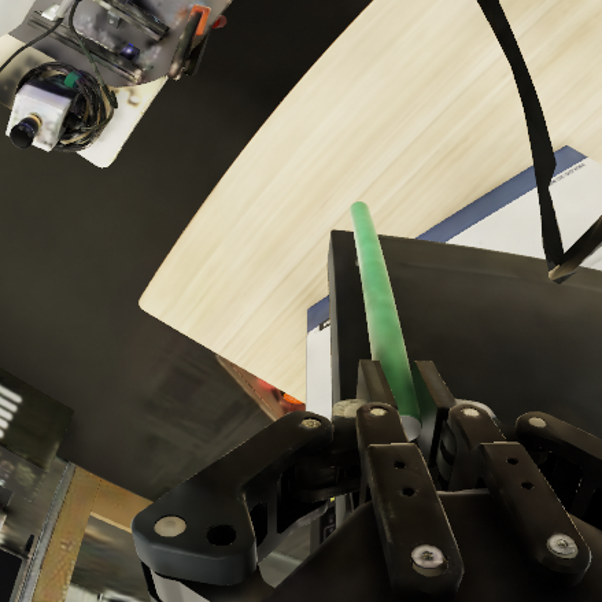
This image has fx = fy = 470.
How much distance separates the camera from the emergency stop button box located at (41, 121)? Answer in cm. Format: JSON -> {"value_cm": 54.4}
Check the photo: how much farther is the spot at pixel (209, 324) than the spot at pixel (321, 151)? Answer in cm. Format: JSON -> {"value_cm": 16.2}
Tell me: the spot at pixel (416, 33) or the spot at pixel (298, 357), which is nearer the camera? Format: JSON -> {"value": "spot at pixel (416, 33)"}
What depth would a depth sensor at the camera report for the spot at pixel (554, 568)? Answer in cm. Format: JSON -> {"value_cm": 6.1}
